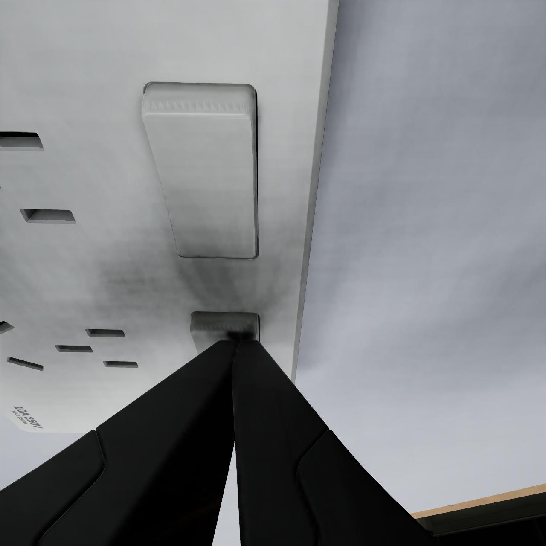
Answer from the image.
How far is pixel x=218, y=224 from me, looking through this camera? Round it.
around 6 cm

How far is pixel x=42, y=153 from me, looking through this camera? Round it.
around 5 cm

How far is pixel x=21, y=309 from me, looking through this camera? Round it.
around 8 cm

